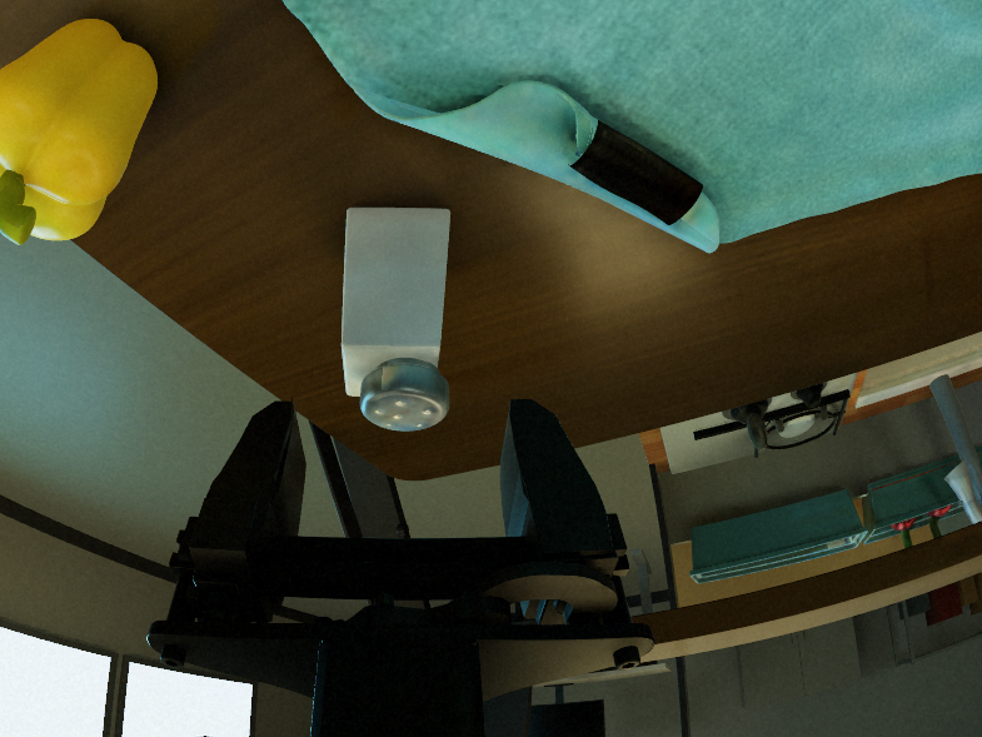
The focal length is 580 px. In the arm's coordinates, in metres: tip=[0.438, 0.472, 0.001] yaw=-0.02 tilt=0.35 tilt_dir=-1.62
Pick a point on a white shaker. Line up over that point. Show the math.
White shaker: pixel (385, 374)
Going straight down, the gripper lands at: (404, 396)
Gap right in the image ≈ -0.006 m
Gap up in the image ≈ 0.002 m
Image right, in the arm's axes = (cos(yaw), sin(yaw)) = (cos(-0.02), sin(-0.02)) = (1.000, -0.020)
Image up, in the arm's axes = (-sin(yaw), cos(yaw)) = (0.020, 1.000)
Move = gap right × image right + gap up × image up = -0.006 × (1.000, -0.020) + 0.002 × (0.020, 1.000) = (-0.006, 0.002) m
Goal = tip + move = (0.438, 0.472) + (-0.006, 0.002) = (0.432, 0.474) m
Length of the move = √((-0.006)² + 0.002²) = 0.006 m
Lined up before the move (within 0.02 m)? 0.006 < 0.02, so yes
